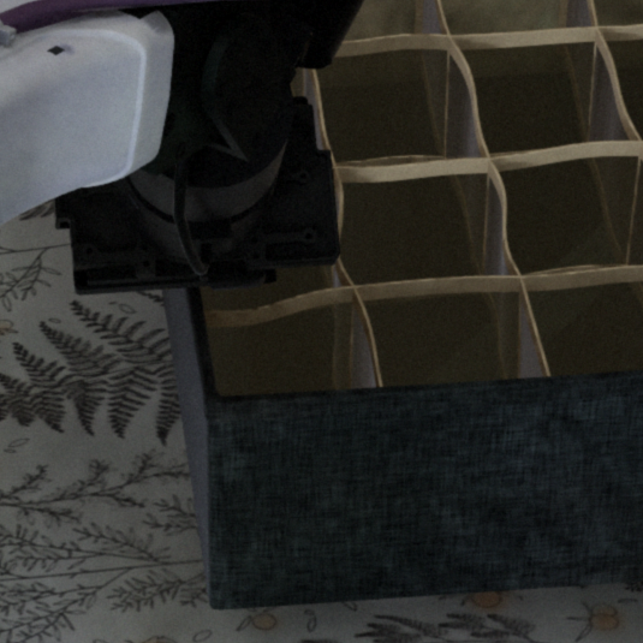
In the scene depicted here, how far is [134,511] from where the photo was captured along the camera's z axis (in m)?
1.520

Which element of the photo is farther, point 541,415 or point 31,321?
point 31,321

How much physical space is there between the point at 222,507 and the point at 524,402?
0.119 metres

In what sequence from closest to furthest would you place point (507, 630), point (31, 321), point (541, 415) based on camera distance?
point (541, 415), point (507, 630), point (31, 321)

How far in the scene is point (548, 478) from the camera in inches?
54.69

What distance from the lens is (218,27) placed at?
46.79 inches

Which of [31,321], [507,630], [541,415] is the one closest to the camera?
[541,415]

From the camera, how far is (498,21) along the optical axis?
164.5 cm

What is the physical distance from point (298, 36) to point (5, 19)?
0.537ft

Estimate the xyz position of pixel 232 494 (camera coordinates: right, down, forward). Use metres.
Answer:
(-0.033, 0.064, 1.376)

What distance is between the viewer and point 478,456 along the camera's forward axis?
1377 millimetres

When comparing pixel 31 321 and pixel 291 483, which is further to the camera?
pixel 31 321

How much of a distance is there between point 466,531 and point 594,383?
3.31 inches

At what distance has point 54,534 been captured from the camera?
1.507 m

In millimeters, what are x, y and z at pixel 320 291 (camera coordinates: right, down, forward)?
(0, -11, 1421)

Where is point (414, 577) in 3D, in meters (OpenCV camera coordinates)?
(0.035, 0.097, 1.415)

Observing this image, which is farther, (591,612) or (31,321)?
(31,321)

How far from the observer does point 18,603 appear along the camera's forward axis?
1.475 m

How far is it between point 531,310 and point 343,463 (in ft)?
0.335

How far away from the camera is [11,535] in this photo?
1.506m

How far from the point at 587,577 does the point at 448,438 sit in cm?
9.6

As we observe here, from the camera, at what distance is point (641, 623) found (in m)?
1.478

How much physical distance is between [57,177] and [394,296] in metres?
0.308
